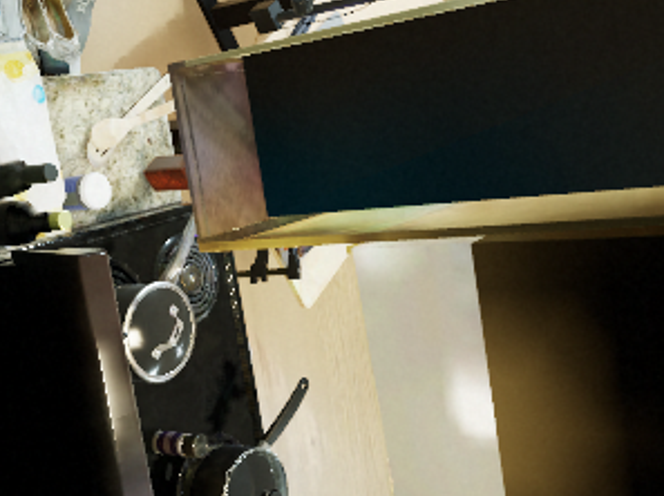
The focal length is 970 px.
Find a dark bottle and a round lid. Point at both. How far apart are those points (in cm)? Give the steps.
Dark bottle: pixel (5, 229), depth ≈ 151.8 cm
Round lid: pixel (150, 329), depth ≈ 168.9 cm
Offset across the image ≈ 27.2 cm
Depth offset = 168.9 − 151.8 = 17.1 cm
Straight-line distance = √(offset across the image² + depth offset²) = √(27.2² + 17.1²) = 32.1 cm
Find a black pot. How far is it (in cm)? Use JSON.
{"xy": [215, 477], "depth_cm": 189.6}
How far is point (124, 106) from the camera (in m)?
1.926
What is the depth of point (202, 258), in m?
1.986
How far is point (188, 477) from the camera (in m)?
1.994
